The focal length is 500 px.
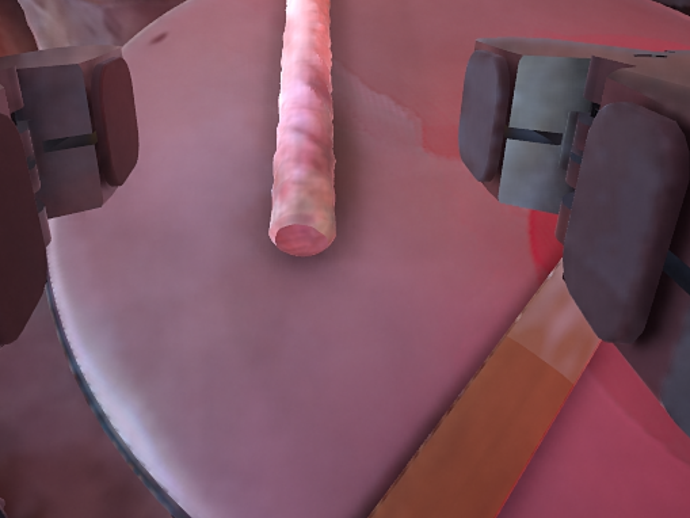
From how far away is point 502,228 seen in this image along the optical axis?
215 mm

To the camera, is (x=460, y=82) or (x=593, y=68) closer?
(x=593, y=68)

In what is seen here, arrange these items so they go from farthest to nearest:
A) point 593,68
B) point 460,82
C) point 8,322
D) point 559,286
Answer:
point 460,82 → point 559,286 → point 593,68 → point 8,322

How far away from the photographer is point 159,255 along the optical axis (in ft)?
0.61

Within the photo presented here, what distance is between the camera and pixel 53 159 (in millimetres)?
99

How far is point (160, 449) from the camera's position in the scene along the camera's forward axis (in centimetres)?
15.2

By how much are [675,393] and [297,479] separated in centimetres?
11.4

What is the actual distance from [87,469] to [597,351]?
0.93 metres

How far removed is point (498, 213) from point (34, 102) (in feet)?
0.58

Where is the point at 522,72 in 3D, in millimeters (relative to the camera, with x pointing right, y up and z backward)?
(36, 40, -107)

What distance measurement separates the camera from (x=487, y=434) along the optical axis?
163 mm

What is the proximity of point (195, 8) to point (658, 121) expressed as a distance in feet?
0.96

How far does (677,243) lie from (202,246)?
0.527 feet

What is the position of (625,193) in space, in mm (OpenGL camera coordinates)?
(34, 9, -67)

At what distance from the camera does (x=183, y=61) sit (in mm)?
254

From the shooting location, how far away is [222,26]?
0.904 ft

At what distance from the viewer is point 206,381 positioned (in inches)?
6.49

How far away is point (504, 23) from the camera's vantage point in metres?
0.30

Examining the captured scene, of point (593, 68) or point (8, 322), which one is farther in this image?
point (593, 68)

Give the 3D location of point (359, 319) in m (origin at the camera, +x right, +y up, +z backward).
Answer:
(0.003, -0.020, -0.184)

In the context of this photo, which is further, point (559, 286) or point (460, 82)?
point (460, 82)

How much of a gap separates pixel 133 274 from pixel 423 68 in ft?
0.61

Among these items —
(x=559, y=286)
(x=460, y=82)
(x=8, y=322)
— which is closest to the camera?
(x=8, y=322)
